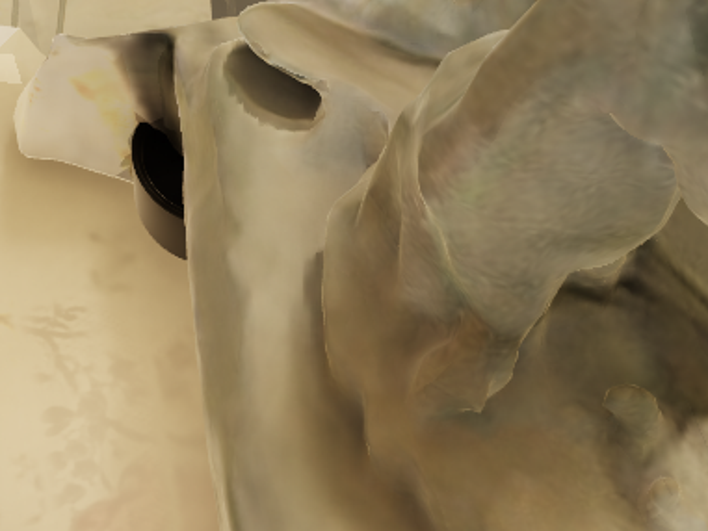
Q: Tell me which of the spot at pixel <62, 78> and the spot at pixel <272, 309> sits nearer to the lens.
A: Depth-wise, of the spot at pixel <62, 78> and the spot at pixel <272, 309>, the nearer is the spot at pixel <272, 309>.
Q: So how far away from us is the spot at pixel <281, 407> in this picture?
A: As far as I can tell, the spot at pixel <281, 407> is 237 millimeters from the camera.
Q: In this photo, does the spot at pixel <268, 84> lie less than 170 millimeters from the point the shot was taken from? Yes or no?
A: no
Q: ok so the spot at pixel <677, 344> and the spot at pixel <619, 188>, which one is further away from the camera in this shot
A: Between the spot at pixel <677, 344> and the spot at pixel <619, 188>, the object deeper in the scene is the spot at pixel <677, 344>.
Q: What's the distance between the spot at pixel <272, 309> and the spot at pixel <619, 188>?
A: As the crow flies, the spot at pixel <272, 309> to the spot at pixel <619, 188> is 96 millimeters.
Q: How far is the spot at pixel <62, 78> from the spot at pixel <677, 344>?
A: The spot at pixel <62, 78> and the spot at pixel <677, 344> are 189 millimeters apart.
Q: Now find how far the spot at pixel <186, 173> is from the spot at pixel <281, 407>.
A: As the crow flies, the spot at pixel <281, 407> to the spot at pixel <186, 173> is 83 millimeters.
